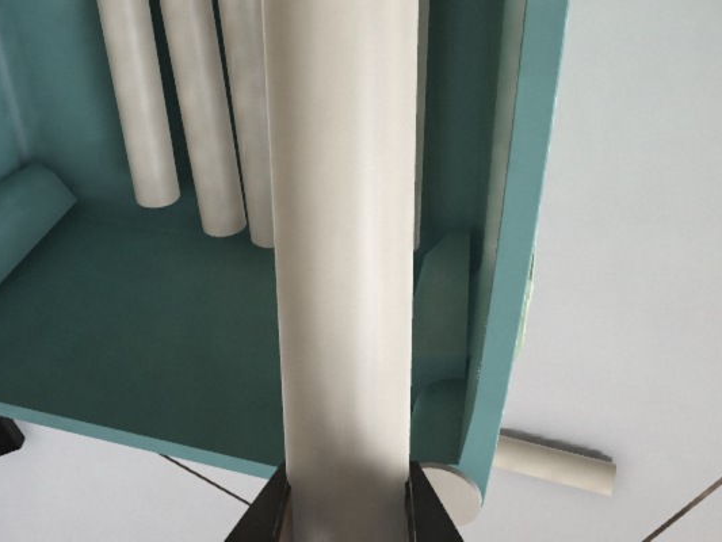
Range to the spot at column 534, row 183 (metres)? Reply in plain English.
Relative to the camera, the spot at column 534, row 183 sits at a depth of 0.163 m.

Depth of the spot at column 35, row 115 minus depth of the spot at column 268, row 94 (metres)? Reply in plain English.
Relative to the camera, the spot at column 35, row 115 is deeper than the spot at column 268, row 94 by 0.234 m.

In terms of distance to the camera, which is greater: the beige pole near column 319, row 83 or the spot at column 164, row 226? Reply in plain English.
Ranking the beige pole near column 319, row 83 and the spot at column 164, row 226 by depth, the farther comes out as the spot at column 164, row 226.

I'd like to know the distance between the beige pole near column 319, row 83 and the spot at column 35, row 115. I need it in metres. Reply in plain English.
Between the beige pole near column 319, row 83 and the spot at column 35, row 115, the distance is 0.270 m.

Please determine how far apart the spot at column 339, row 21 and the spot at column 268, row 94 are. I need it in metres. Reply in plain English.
The Euclidean distance from the spot at column 339, row 21 to the spot at column 268, row 94 measures 0.012 m.

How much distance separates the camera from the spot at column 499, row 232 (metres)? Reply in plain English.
From the viewpoint of this photo, the spot at column 499, row 232 is 0.172 m away.

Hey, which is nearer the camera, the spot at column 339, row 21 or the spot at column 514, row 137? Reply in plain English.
Of the spot at column 339, row 21 and the spot at column 514, row 137, the one in front from the camera's view is the spot at column 339, row 21.

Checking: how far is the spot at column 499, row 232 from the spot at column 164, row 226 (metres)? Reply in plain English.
The spot at column 499, row 232 and the spot at column 164, row 226 sit about 0.182 m from each other.

